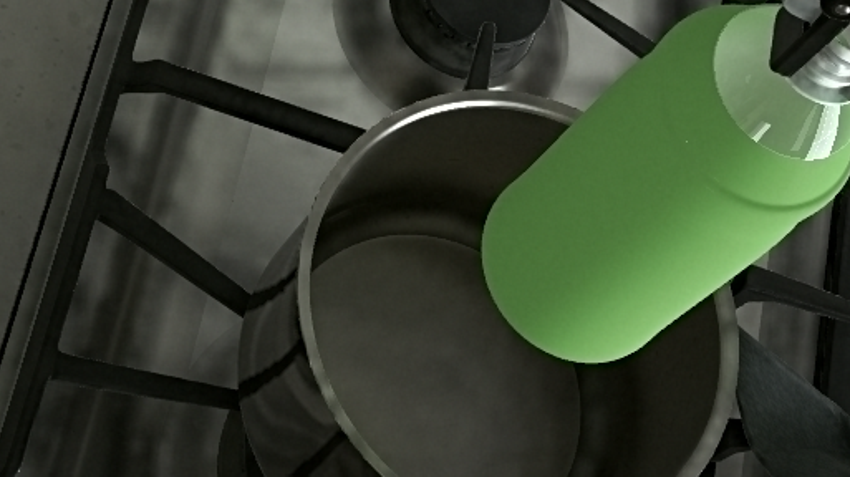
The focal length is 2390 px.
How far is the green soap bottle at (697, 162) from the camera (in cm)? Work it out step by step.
Real size ≈ 6.9 cm
Edge pixels: (618, 77), (774, 244)
Size in the image = √((774 − 618)² + (244 − 77)²) = 229 px
Distance from the camera = focal length × real size ÷ size in the image = 2390 × 6.9 ÷ 229 = 72.0 cm
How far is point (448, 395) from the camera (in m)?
0.935
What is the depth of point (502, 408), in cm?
94.3
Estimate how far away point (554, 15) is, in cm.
113.7
